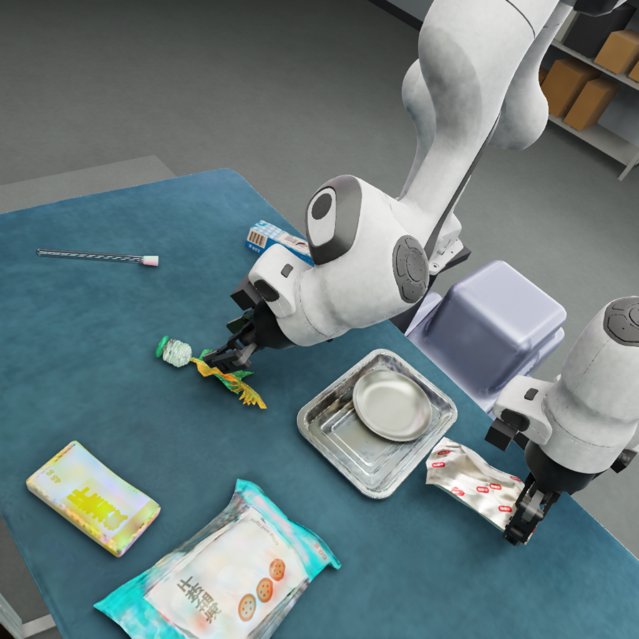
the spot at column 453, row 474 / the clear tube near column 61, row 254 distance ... 28.6 inches
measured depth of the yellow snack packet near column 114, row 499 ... 24.8 inches
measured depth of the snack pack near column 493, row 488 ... 26.6 inches
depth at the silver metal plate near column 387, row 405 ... 33.4 inches
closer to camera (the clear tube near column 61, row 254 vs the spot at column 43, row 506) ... the spot at column 43, row 506
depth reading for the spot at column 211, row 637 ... 21.4 inches
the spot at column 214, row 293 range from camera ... 36.5 inches
